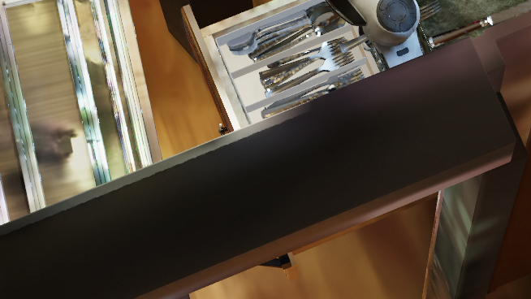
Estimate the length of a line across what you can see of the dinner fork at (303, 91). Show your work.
Actual size ≈ 19.3 cm
Edges: (264, 108), (361, 68)
Size in the image = √((361 - 264)² + (108 - 68)²) = 105 px
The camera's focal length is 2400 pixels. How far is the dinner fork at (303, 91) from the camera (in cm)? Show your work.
Depth = focal length × actual size / size in the image = 2400 × 19.3 / 105 = 441.1 cm
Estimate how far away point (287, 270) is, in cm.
429.1
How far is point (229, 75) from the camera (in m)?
4.446
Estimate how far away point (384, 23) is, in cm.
396.8
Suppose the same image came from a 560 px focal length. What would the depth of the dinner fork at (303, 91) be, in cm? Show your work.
Depth = focal length × actual size / size in the image = 560 × 19.3 / 105 = 102.9 cm
